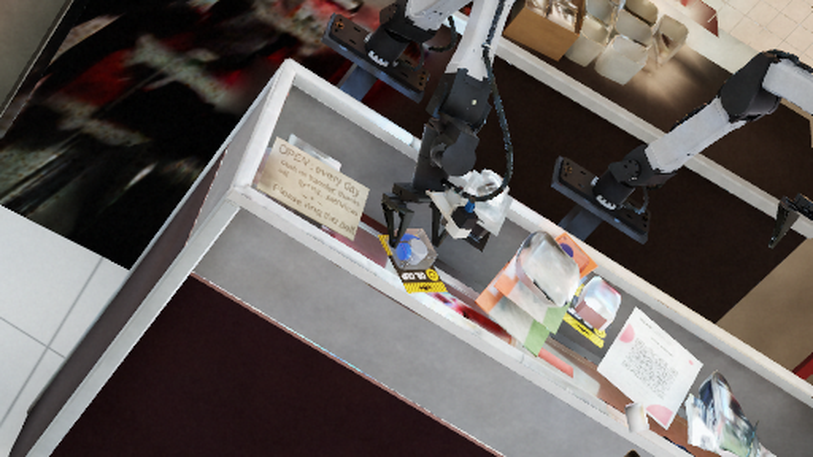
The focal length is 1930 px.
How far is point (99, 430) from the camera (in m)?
3.45
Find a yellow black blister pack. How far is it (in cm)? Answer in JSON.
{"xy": [596, 299], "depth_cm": 330.6}
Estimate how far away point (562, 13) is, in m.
3.97
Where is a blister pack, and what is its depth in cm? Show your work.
Pixel: (551, 291)
Opposite edges: (515, 255), (571, 299)
Span in the image = √((571 − 515)² + (299 − 255)²) = 71 px
Physical span ≈ 11.8 cm
Depth = focal length × physical span / span in the image = 1930 × 11.8 / 71 = 320.8 cm
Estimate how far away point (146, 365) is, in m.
3.33
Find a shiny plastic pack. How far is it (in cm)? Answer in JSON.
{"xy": [732, 419], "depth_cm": 329.3}
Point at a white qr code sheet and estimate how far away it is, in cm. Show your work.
Pixel: (637, 359)
Opposite edges: (616, 338), (684, 396)
Span in the image = √((684 − 616)² + (396 − 338)²) = 89 px
Physical span ≈ 15.5 cm
Depth = focal length × physical span / span in the image = 1930 × 15.5 / 89 = 336.1 cm
